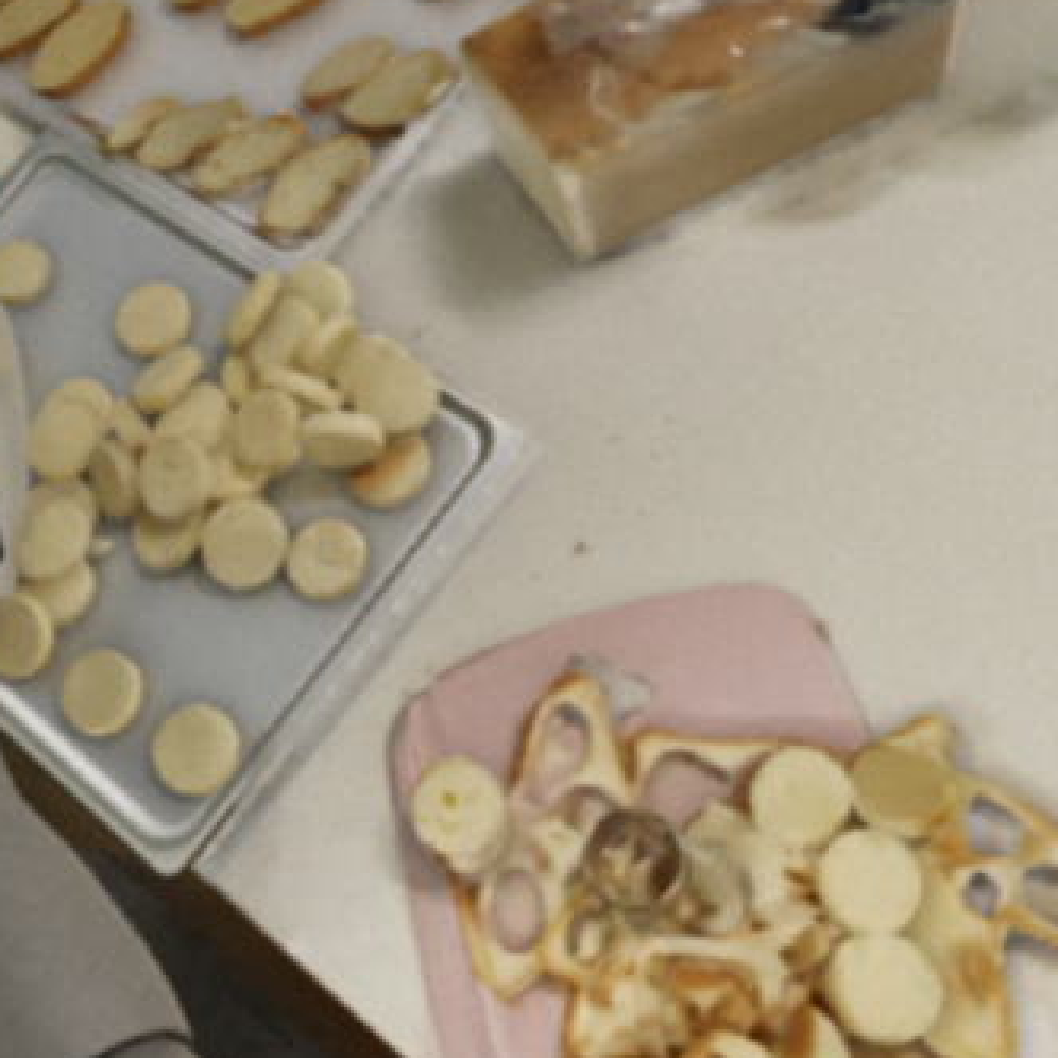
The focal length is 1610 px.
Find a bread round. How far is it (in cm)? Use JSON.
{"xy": [454, 795], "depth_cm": 87.5}
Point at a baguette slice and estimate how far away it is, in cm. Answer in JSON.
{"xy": [227, 167], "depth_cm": 111.7}
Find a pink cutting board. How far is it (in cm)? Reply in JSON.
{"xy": [715, 689], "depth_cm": 88.3}
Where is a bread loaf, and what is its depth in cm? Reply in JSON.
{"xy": [686, 78], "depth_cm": 89.3}
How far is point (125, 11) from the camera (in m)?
1.21
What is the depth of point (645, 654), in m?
0.90
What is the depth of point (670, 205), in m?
0.98
